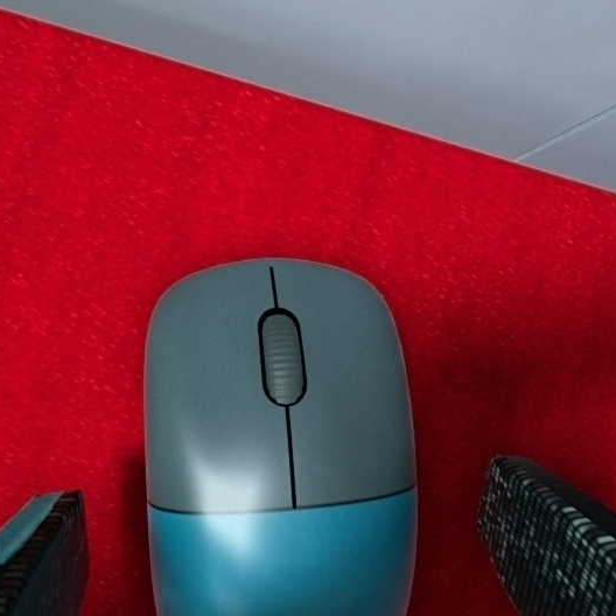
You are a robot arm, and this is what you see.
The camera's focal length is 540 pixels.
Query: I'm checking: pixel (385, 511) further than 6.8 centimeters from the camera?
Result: yes
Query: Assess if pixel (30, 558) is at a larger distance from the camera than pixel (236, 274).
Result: no
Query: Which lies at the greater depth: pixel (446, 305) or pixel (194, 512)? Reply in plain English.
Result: Pixel (446, 305), I'd say.
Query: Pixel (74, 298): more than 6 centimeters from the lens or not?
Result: yes
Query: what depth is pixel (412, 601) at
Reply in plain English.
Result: Estimated at 14.3 centimeters.
